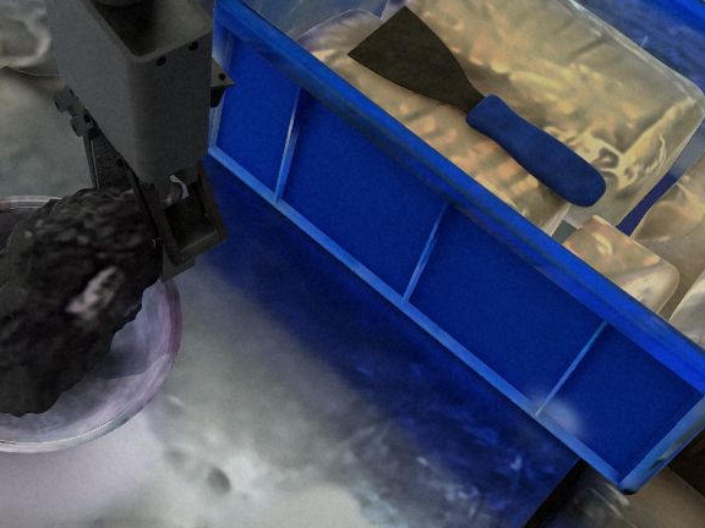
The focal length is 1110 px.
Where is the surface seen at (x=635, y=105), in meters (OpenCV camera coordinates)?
(0.206, -0.116, 0.818)

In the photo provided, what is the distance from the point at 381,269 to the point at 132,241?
0.210 meters

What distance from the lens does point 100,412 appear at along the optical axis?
0.671m

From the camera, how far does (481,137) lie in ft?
2.523

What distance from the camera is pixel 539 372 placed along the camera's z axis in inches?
28.85

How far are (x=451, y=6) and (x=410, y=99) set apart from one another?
0.111m

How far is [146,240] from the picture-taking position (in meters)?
0.633

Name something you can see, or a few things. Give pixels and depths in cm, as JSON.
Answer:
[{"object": "blue plastic crate", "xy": [320, 136], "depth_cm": 74.8}, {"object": "blue handled scraper", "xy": [397, 54], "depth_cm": 79.1}]

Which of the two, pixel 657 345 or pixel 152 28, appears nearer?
pixel 152 28

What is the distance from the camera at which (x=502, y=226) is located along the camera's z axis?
0.662 metres

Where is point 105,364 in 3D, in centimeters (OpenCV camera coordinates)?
(-15.7, 6.4, 70.3)

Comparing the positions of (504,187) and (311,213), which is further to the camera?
(311,213)

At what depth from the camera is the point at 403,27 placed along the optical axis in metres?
0.802

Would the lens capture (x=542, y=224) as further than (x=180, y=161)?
Yes

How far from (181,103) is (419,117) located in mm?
280

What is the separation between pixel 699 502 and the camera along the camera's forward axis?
85.3 centimetres

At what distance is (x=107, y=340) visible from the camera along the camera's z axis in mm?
619

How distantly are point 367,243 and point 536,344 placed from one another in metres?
0.139
